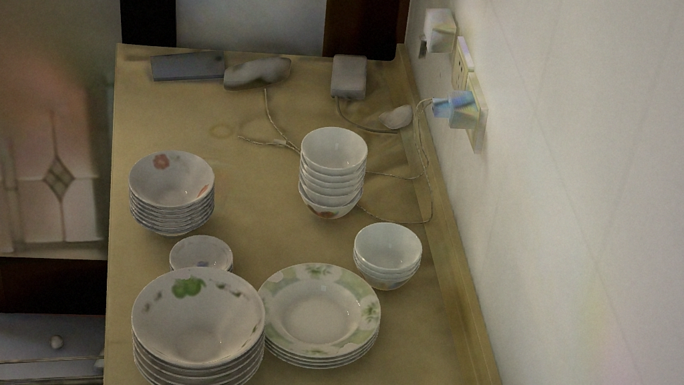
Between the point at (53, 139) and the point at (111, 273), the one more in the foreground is the point at (111, 273).
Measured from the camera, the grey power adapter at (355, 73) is 2.4 m away.
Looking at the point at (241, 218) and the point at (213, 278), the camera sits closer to the point at (213, 278).
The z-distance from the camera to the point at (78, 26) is 2.5 m.
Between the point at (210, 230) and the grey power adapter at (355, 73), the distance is 0.5 m.
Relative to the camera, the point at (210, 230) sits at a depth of 2.1 m.
